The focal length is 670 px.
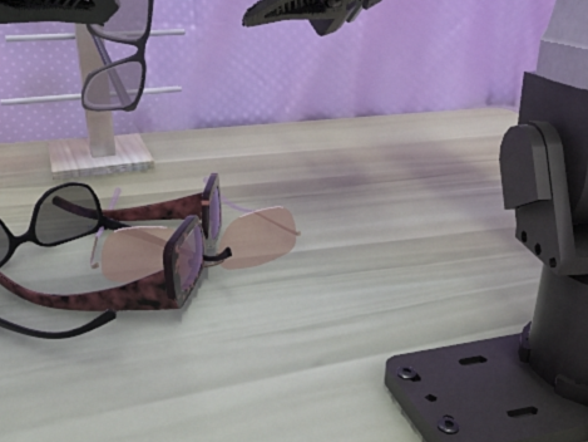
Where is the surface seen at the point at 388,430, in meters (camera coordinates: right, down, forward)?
(0.044, 0.098, 0.318)

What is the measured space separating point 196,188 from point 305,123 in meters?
0.232

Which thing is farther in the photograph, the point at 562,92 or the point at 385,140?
the point at 385,140

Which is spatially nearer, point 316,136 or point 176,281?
point 176,281

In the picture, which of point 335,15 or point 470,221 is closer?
point 335,15

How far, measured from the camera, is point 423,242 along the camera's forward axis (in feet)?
1.637

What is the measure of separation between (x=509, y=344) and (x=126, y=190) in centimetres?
35.6

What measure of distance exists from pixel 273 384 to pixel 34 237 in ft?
0.734

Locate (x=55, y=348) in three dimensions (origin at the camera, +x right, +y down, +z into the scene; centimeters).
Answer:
(-13.4, 7.1, 36.7)

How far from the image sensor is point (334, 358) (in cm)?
36.7

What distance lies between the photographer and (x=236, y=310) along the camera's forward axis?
1.338ft

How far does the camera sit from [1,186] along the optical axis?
586 millimetres

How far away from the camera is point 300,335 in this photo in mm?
385

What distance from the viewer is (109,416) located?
31.9 cm

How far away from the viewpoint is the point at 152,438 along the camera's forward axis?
306 millimetres

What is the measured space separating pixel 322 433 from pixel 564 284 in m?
0.130

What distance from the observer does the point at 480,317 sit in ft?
1.342
